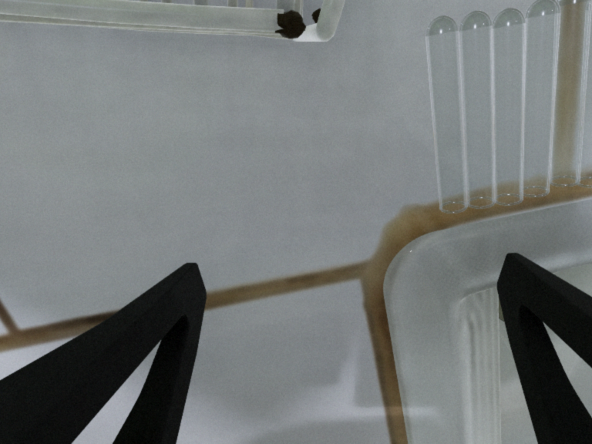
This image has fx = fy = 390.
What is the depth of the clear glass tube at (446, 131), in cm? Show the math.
True size ≈ 7.2 cm
Opposite edges: (441, 15), (451, 213)
Apparent size = √((451 - 441)² + (213 - 15)²) = 198 px
Depth = focal length · true size / apparent size = 390 · 7.2 / 198 = 14.2 cm
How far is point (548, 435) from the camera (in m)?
0.093
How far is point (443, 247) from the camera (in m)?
0.174
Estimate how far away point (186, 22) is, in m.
0.071
